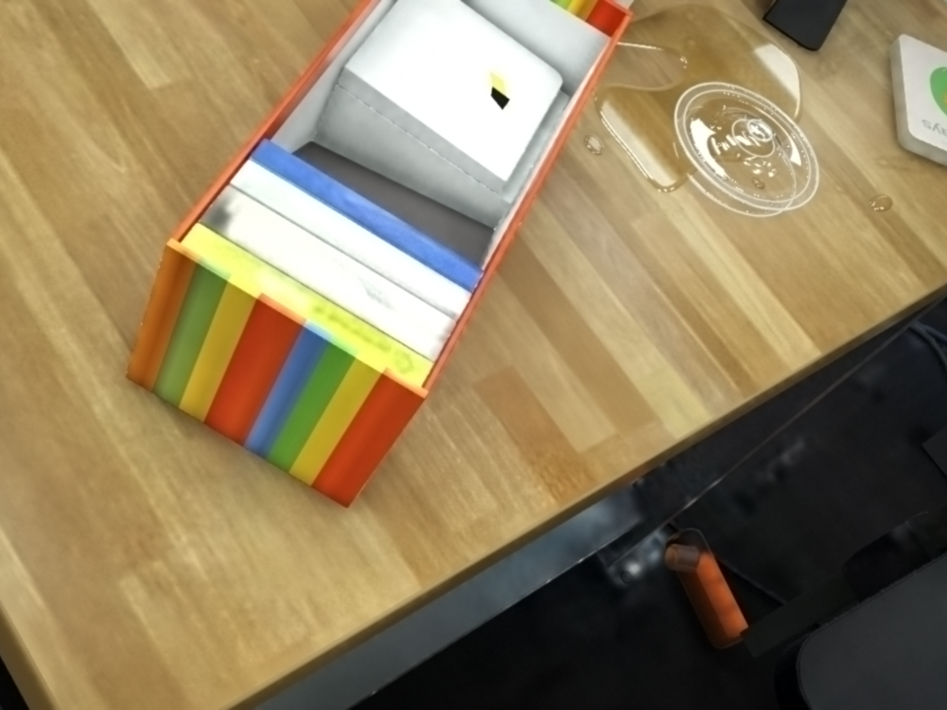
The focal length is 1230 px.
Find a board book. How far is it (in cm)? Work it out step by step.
Pixel: (229, 215)
Edge pixels: (212, 203), (445, 343)
Span in the image = √((445 − 212)² + (343 − 203)²) = 272 px
Physical span ≈ 10.0 cm
Distance from the camera = focal length × physical span / span in the image = 1230 × 10.0 / 272 = 45.2 cm
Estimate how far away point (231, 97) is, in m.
0.609
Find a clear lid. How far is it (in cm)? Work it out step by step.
Pixel: (768, 147)
Edge pixels: (680, 97), (803, 205)
Span in the image = √((803 − 680)² + (205 − 97)²) = 164 px
Physical span ≈ 9.3 cm
Distance from the camera = focal length × physical span / span in the image = 1230 × 9.3 / 164 = 69.8 cm
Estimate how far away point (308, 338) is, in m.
0.438
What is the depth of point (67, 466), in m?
0.477
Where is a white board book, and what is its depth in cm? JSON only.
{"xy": [933, 90], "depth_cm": 80.9}
